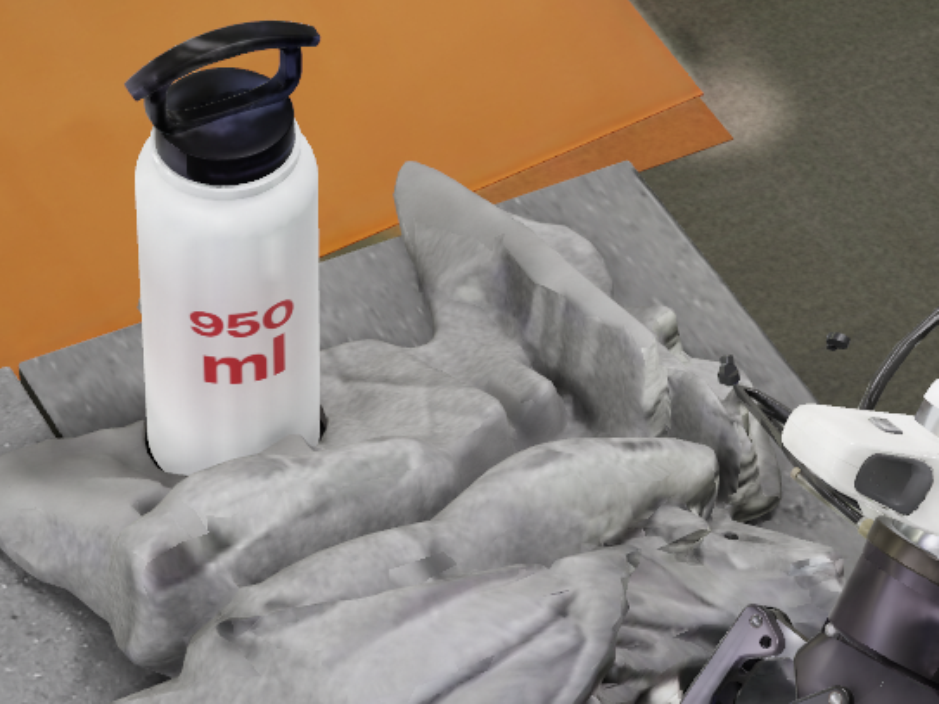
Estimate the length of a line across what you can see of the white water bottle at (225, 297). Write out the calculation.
Physical span ≈ 8.9 cm
Opposite edges: (141, 302), (318, 293)
Span in pixels = √((318 - 141)² + (302 - 293)²) = 177 px
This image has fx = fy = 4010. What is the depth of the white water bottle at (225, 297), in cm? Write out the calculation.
Distance from the camera = focal length · physical span / span in pixels = 4010 · 8.9 / 177 = 201.6 cm
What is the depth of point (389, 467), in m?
2.001
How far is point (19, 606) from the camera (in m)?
2.045
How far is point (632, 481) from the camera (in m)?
1.989
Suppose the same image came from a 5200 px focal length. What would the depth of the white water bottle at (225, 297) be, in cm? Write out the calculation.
Distance from the camera = focal length · physical span / span in pixels = 5200 · 8.9 / 177 = 261.5 cm
